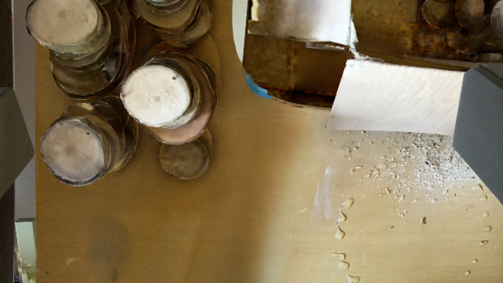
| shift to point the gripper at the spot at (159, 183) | 79 millimetres to the left, 205 millimetres down. |
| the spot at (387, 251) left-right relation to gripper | Right. |
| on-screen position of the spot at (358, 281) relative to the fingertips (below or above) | Below. |
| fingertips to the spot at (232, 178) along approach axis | 267 millimetres. |
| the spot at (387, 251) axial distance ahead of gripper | 254 millimetres. |
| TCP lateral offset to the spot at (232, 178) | 9 millimetres to the left. |
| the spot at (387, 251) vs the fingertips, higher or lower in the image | Lower. |
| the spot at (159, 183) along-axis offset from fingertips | 261 millimetres. |
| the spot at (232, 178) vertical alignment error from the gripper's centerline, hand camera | 205 millimetres down. |
